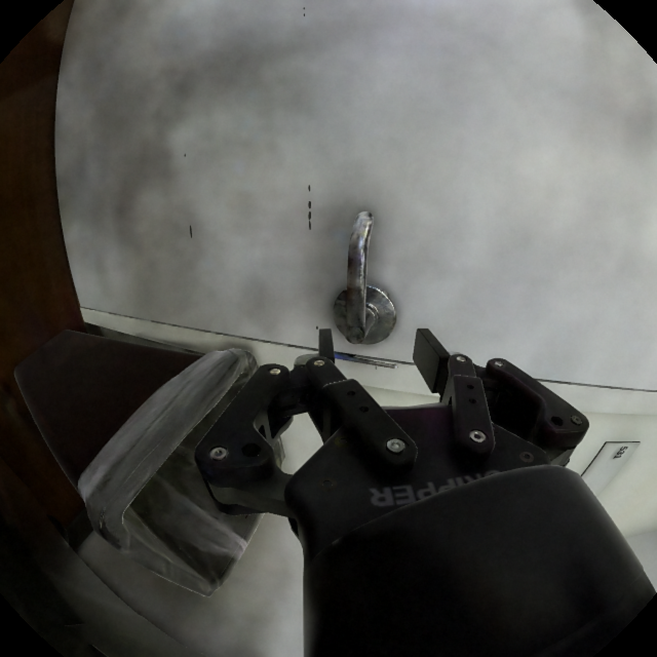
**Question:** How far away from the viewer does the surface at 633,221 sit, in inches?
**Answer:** 8.1 in.

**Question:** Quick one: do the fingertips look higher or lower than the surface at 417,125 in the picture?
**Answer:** Lower.

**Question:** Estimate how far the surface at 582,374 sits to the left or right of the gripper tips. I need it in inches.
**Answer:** Right 14.2 in.

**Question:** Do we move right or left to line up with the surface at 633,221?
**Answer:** Right.

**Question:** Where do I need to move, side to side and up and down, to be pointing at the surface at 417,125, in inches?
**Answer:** Right 3.2 in and up 7.3 in.

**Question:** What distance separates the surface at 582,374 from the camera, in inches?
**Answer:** 12.5 in.

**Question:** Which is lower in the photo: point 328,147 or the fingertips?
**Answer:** The fingertips.

